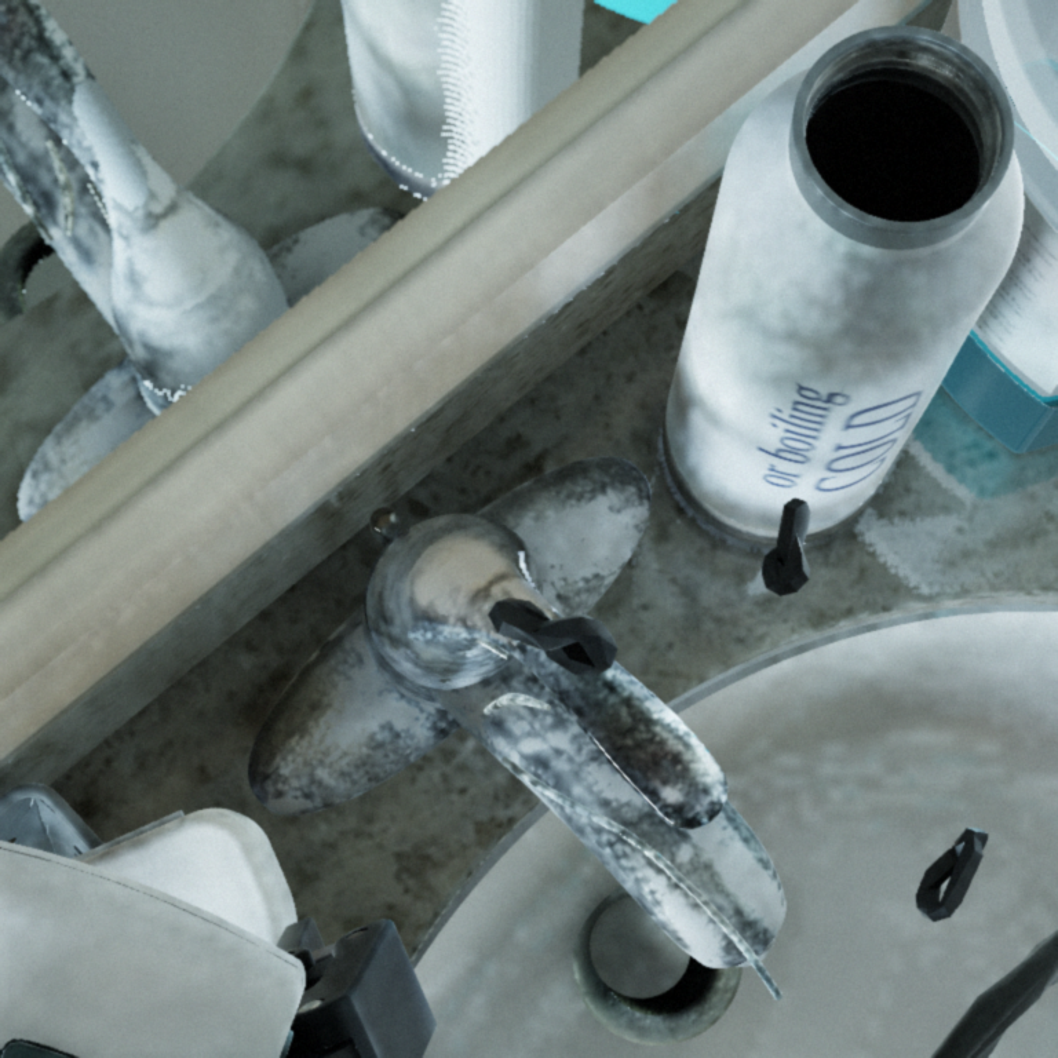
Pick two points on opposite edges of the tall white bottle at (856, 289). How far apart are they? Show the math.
Physical size ≈ 7.3 cm
Edge pixels: (704, 252), (976, 319)
Apparent size = sqrt((976 - 704)^2 + (319 - 252)^2) = 280 px
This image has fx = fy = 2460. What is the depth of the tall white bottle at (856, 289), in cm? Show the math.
Distance from the camera = focal length * physical size / apparent size = 2460 * 7.3 / 280 = 64.1 cm
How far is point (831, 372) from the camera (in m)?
0.611
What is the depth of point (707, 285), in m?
0.641
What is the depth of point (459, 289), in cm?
66.4
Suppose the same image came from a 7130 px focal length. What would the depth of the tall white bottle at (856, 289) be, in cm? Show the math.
Distance from the camera = focal length * physical size / apparent size = 7130 * 7.3 / 280 = 185.9 cm
